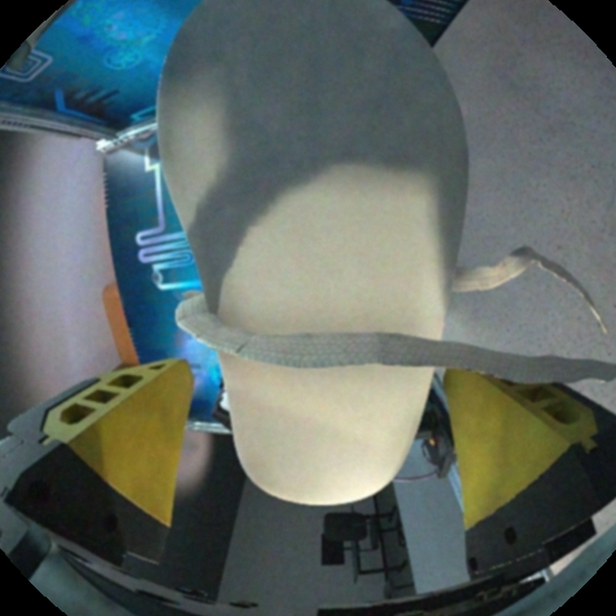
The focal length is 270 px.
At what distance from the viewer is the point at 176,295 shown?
751mm

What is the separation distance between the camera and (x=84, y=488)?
1.44 inches

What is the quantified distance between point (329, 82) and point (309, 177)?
3.3 cm

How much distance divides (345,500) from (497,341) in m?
0.33

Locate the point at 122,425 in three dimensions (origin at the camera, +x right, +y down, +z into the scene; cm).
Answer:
(-5.0, 3.2, 5.6)

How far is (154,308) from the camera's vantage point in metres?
0.77

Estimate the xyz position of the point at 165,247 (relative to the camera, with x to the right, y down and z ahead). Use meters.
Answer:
(-0.418, -0.179, 0.704)

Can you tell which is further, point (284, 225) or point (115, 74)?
point (115, 74)

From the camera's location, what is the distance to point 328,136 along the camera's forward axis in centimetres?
6.8

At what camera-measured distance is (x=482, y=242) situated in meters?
0.34

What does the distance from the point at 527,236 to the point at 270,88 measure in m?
0.33

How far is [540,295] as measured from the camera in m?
0.23

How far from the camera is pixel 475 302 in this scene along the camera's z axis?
0.38 meters

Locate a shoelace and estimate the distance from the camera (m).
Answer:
(342, 346), 0.056 m

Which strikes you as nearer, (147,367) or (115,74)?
(147,367)

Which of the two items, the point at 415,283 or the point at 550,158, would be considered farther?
the point at 550,158

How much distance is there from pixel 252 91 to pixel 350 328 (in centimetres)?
8.3

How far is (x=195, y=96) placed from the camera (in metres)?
0.06
